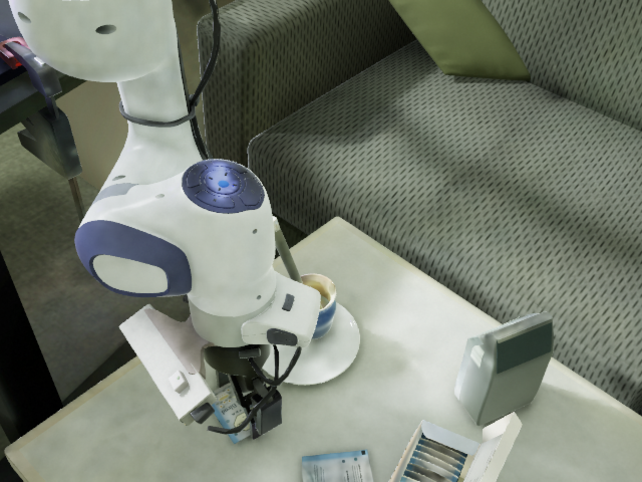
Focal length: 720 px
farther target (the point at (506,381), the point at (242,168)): the point at (506,381)
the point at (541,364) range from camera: 81 centimeters
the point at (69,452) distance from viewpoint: 82 centimeters
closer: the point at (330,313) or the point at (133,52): the point at (133,52)
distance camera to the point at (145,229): 63 centimeters
